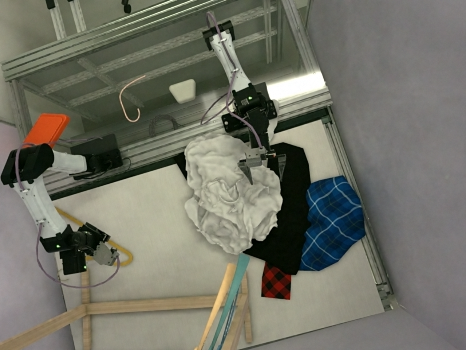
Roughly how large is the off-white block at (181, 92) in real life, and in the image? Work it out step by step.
Physical size ≈ 8.7 cm
Edge pixels: (173, 95), (195, 88)
Size in the image = sqrt((195 - 173)^2 + (95 - 88)^2) = 23 px
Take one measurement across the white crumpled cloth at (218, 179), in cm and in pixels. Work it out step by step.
Physical size ≈ 42.7 cm
Edge pixels: (189, 143), (265, 238)
Size in the image = sqrt((265 - 189)^2 + (238 - 143)^2) = 122 px
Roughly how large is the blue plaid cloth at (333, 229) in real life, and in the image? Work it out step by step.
Physical size ≈ 31.4 cm
Edge pixels: (330, 265), (339, 175)
Size in the image = sqrt((339 - 330)^2 + (265 - 175)^2) = 90 px
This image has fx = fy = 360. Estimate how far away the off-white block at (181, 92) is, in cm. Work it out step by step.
Depth = focal length * physical size / size in the image = 360 * 8.7 / 23 = 136.2 cm
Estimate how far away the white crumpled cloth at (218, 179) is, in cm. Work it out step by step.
Depth = focal length * physical size / size in the image = 360 * 42.7 / 122 = 126.0 cm
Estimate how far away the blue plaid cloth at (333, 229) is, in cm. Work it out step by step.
Depth = focal length * physical size / size in the image = 360 * 31.4 / 90 = 125.6 cm
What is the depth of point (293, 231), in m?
1.220
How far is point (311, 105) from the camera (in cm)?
131.4
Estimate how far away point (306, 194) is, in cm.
125.5
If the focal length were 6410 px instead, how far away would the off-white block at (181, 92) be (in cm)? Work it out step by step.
Depth = focal length * physical size / size in the image = 6410 * 8.7 / 23 = 2424.7 cm
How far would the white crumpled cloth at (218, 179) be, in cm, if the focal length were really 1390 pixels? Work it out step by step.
Depth = focal length * physical size / size in the image = 1390 * 42.7 / 122 = 486.5 cm
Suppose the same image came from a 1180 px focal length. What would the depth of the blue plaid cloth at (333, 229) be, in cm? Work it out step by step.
Depth = focal length * physical size / size in the image = 1180 * 31.4 / 90 = 411.7 cm
